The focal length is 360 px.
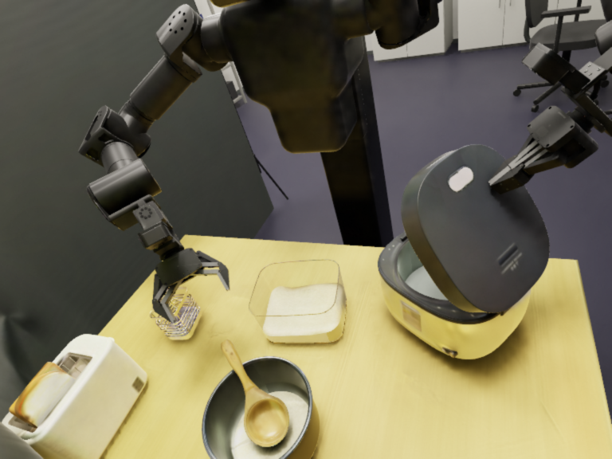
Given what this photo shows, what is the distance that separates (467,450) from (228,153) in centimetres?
194.5

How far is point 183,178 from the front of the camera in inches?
73.94

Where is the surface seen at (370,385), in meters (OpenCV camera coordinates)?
(0.129, 0.314, 0.725)

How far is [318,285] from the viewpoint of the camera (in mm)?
919

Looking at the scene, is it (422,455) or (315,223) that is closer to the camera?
(422,455)

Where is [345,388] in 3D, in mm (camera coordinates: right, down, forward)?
(80, 324, 733)

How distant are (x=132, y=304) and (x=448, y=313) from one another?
3.036 ft

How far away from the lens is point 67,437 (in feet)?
2.234

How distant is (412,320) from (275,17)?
648 millimetres

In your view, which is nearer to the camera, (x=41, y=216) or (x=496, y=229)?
(x=496, y=229)

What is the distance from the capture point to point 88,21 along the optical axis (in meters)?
1.403

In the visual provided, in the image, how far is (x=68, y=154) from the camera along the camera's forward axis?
4.487 feet

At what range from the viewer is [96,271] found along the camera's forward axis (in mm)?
1464

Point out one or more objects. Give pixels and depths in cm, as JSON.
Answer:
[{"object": "wooden spoon", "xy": [260, 423], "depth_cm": 69.2}, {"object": "clear plastic container", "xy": [307, 327], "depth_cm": 78.5}, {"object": "metal wire basket", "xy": [191, 320], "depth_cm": 97.5}, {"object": "rice cooker", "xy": [449, 228], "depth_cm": 55.3}]

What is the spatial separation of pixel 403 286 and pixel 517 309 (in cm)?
20.1

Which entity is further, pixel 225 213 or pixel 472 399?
pixel 225 213

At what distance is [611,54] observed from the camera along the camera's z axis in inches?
17.93

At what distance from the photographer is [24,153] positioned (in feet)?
4.070
